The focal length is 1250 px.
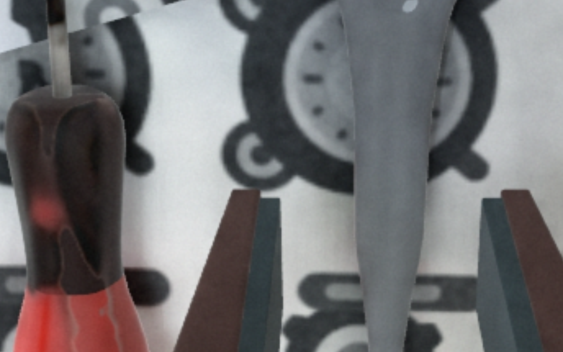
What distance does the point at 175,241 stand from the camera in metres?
0.230

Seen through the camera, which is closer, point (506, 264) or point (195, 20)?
point (506, 264)

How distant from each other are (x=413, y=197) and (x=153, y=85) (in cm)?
4.9

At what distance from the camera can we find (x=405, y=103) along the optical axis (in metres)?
0.209

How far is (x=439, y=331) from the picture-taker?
23.5 cm

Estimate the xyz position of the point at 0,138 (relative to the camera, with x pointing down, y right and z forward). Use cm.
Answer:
(-0.7, -4.9, 22.3)

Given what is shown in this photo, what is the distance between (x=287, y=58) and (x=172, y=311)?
0.181 ft

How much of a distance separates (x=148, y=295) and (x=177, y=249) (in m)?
0.011

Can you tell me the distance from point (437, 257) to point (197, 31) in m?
0.060

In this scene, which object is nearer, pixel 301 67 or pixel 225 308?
pixel 225 308

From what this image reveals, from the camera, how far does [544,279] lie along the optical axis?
0.159 m

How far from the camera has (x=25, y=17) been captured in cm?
20.8

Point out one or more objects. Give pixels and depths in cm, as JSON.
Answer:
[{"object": "red handled screwdriver", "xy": [82, 284], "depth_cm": 21.5}]

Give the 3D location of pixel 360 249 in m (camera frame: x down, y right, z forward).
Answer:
(0.013, 0.014, 0.224)

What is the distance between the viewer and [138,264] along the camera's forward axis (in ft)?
0.761

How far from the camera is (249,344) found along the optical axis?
148 millimetres

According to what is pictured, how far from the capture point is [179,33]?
0.213m

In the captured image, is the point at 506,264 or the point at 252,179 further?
the point at 252,179
